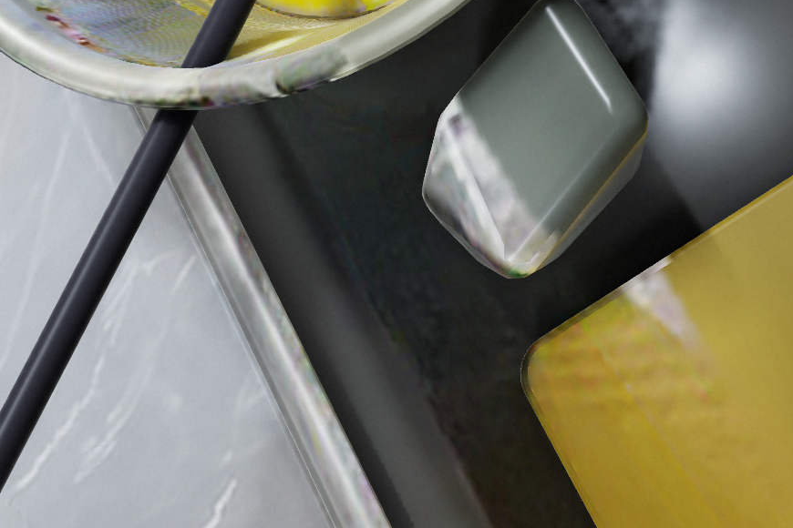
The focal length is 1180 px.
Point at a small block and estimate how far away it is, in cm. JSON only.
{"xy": [517, 115], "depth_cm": 22.7}
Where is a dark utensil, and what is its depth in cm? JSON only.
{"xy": [113, 242], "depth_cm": 21.9}
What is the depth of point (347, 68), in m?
0.22
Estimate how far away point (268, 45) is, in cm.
25.7
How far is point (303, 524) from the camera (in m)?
0.27
